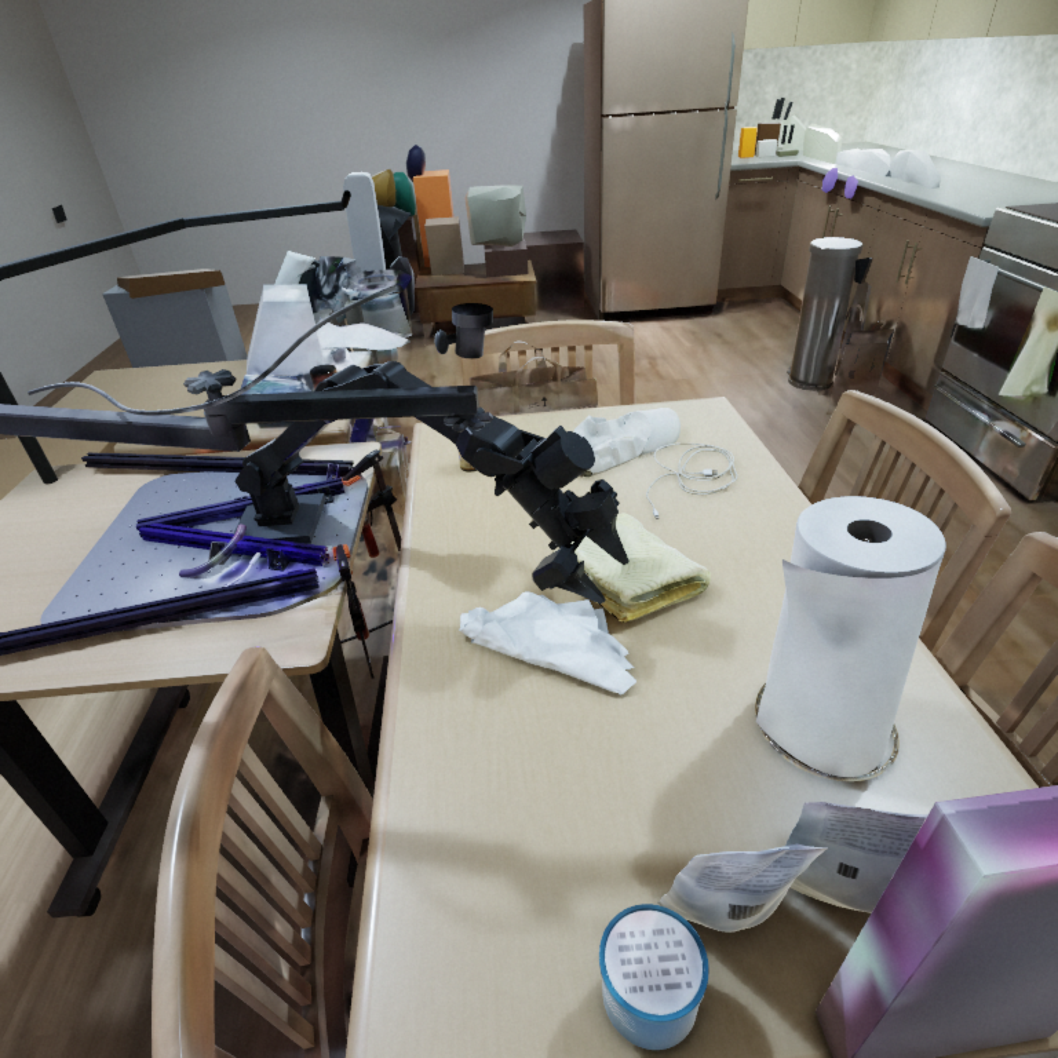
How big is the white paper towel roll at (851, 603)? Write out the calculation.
Real size: about 32.3 cm
Opposite edges: (813, 774), (876, 498)
Size in the image = sqrt((876 - 813)^2 + (774 - 498)^2) = 283 px
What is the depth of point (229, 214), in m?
1.614
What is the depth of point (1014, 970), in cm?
46.0
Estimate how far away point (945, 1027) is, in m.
0.514
